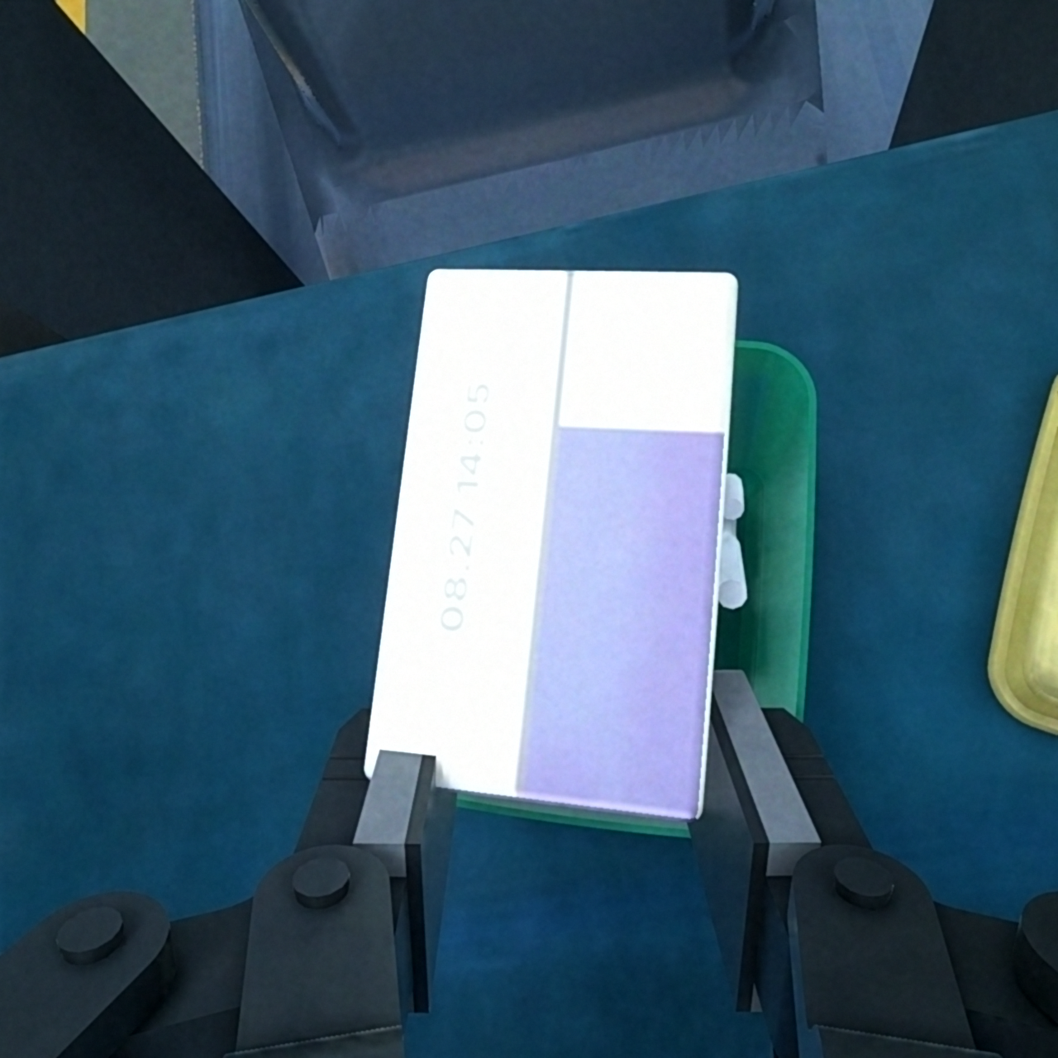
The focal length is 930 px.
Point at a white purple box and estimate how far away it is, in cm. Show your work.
Location: (549, 692)
Edges: (539, 803), (608, 271)
Size in pixels = √((608 - 539)² + (803 - 271)²) = 536 px
Real size ≈ 6.3 cm
Depth = focal length · real size / size in pixels = 930 · 6.3 / 536 = 10.9 cm
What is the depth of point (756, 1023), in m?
0.194
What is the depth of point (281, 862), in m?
0.087
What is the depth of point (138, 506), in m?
0.248
